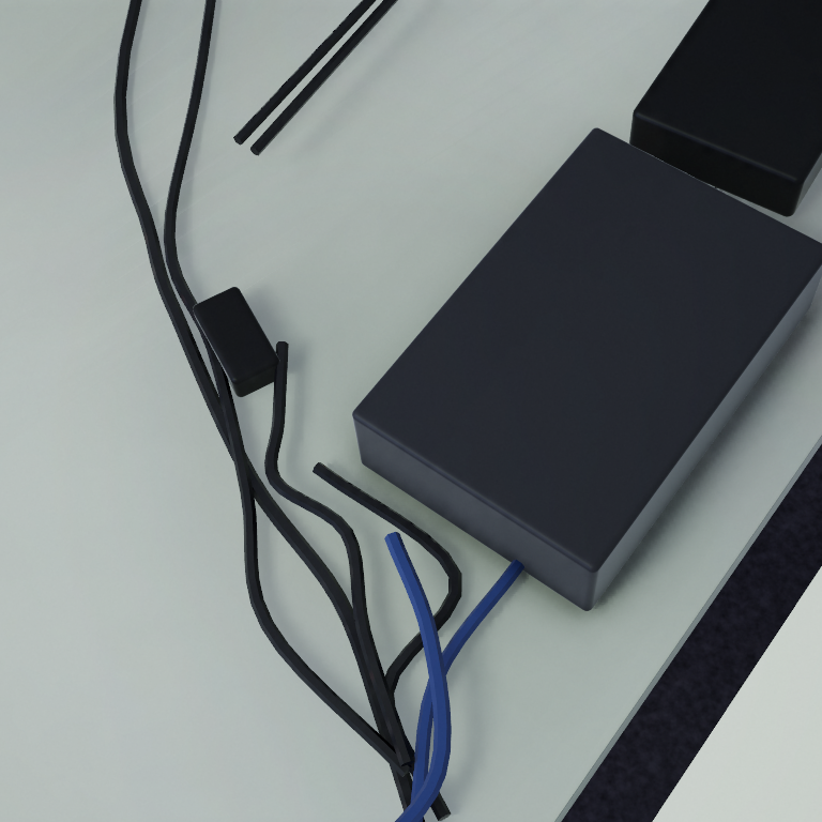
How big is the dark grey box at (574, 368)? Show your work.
True size ≈ 19.5 cm
Endpoints: (459, 528), (708, 184)
Size in the image = √((708 - 459)² + (528 - 184)²) = 425 px
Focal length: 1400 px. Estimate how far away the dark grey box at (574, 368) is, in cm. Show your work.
Depth = focal length × true size / size in the image = 1400 × 19.5 / 425 = 64.2 cm
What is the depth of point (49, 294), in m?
0.70
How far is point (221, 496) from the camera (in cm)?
64.2
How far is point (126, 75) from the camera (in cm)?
76.2
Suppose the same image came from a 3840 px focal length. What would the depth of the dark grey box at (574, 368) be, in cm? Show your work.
Depth = focal length × true size / size in the image = 3840 × 19.5 / 425 = 176.2 cm
